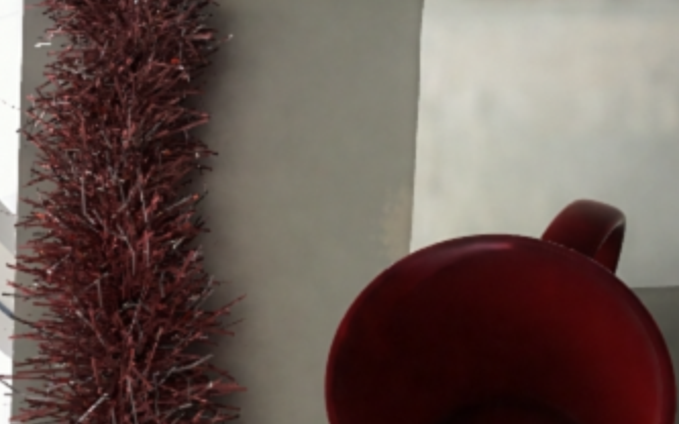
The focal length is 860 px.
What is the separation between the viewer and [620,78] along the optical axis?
0.40m

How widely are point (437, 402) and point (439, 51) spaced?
0.18m

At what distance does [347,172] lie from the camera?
41.0 centimetres

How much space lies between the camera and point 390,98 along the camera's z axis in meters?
0.43

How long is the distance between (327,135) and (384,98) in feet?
0.11

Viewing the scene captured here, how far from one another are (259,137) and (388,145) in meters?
0.07

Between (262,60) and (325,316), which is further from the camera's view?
(262,60)

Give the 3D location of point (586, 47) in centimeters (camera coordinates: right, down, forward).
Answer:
(11.0, -7.4, 40.5)

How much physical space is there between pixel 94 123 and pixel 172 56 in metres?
0.08

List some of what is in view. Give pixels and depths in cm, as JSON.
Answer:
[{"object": "red tinsel garland", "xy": [115, 157], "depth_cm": 40.0}, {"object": "mug", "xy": [563, 380], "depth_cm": 29.6}]

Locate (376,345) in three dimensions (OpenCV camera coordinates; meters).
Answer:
(0.011, 0.040, 0.260)

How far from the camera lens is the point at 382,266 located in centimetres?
37.8

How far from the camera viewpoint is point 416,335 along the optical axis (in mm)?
275

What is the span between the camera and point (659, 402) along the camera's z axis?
0.22 m

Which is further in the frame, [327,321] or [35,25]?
[35,25]

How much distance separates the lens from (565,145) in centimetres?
38.9

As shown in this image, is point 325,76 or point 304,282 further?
point 325,76

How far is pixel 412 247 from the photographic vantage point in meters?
0.38
